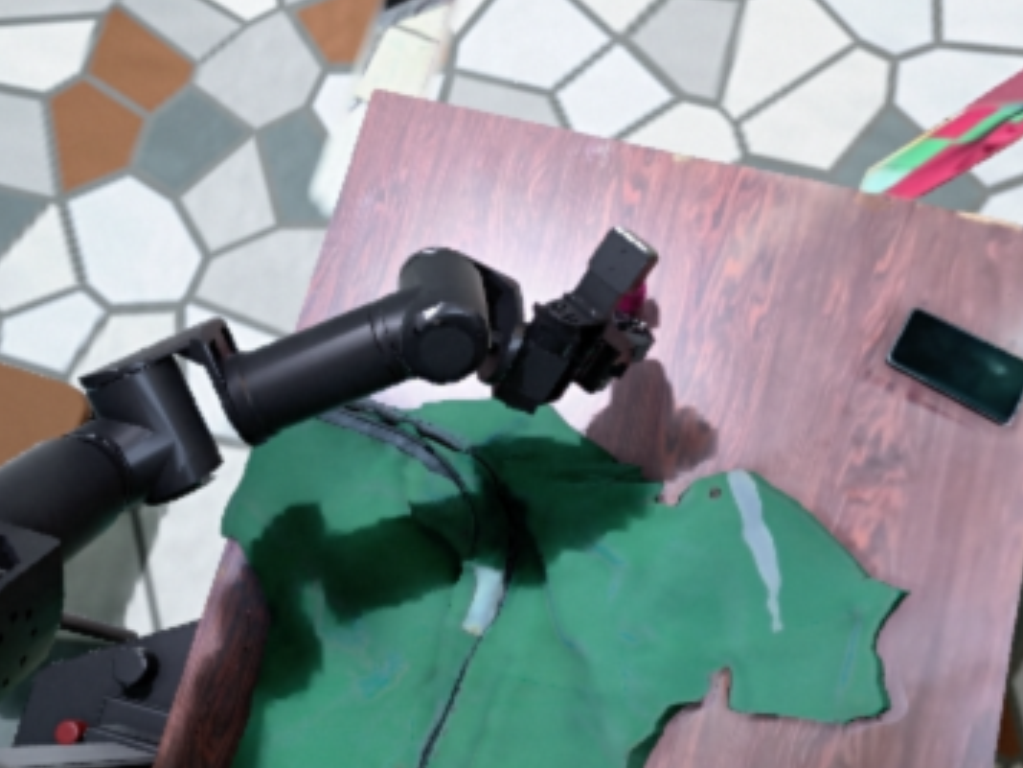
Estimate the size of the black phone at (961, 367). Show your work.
Physical size ≈ 14.9 cm
Endpoints: (896, 335), (1022, 398)
Size in the image = √((1022 - 896)² + (398 - 335)²) = 141 px
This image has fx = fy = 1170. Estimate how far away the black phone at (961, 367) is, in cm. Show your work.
Depth = focal length · physical size / size in the image = 1170 · 14.9 / 141 = 123.6 cm
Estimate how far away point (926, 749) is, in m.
1.191
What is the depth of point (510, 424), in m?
1.303
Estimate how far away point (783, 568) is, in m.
1.236
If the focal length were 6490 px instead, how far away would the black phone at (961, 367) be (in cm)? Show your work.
Depth = focal length · physical size / size in the image = 6490 · 14.9 / 141 = 685.8 cm
